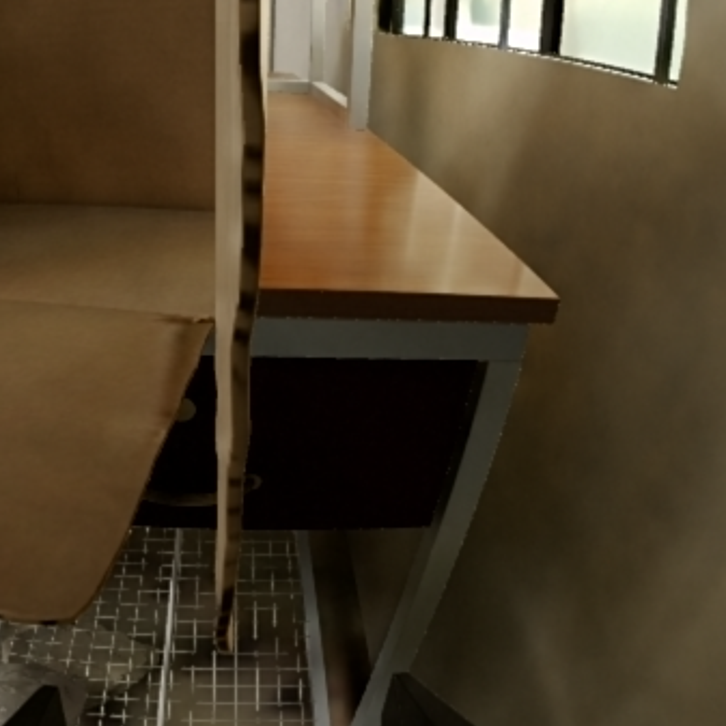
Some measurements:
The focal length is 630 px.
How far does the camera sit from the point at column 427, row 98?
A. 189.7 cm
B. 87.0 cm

B

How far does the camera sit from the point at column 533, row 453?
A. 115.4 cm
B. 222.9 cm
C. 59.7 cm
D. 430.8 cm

C

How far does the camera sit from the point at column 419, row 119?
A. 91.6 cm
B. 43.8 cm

A

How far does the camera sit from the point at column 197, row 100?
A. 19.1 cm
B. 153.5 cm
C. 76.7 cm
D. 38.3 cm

D

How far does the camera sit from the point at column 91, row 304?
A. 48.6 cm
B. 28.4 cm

B

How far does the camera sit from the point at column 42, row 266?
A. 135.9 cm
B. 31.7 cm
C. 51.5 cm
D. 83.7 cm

B

